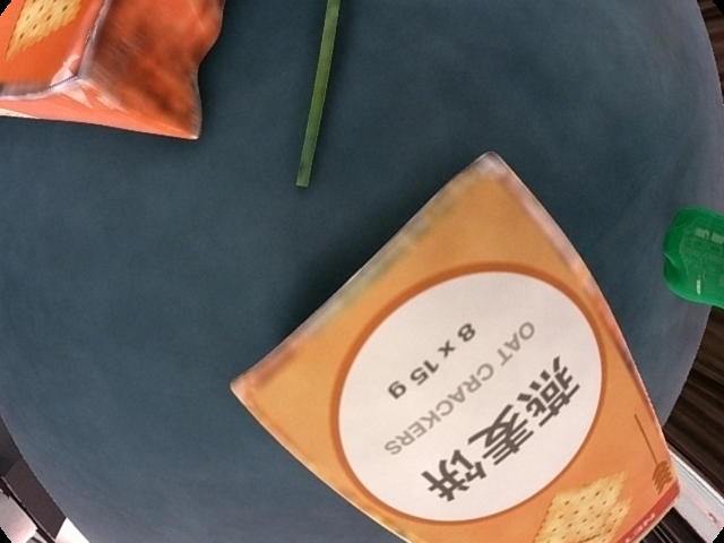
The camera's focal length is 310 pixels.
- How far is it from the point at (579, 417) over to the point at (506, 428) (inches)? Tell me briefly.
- 1.0 inches or so.
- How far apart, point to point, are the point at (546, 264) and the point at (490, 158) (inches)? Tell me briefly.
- Around 1.2 inches.
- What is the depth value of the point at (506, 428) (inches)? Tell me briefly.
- Its depth is about 2.7 inches.
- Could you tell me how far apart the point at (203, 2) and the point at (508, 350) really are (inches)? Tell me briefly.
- 5.5 inches
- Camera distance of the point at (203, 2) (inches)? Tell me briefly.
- The depth is 2.4 inches.
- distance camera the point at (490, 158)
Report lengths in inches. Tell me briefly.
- About 2.7 inches.
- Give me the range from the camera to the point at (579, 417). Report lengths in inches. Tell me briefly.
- It's 2.6 inches away.
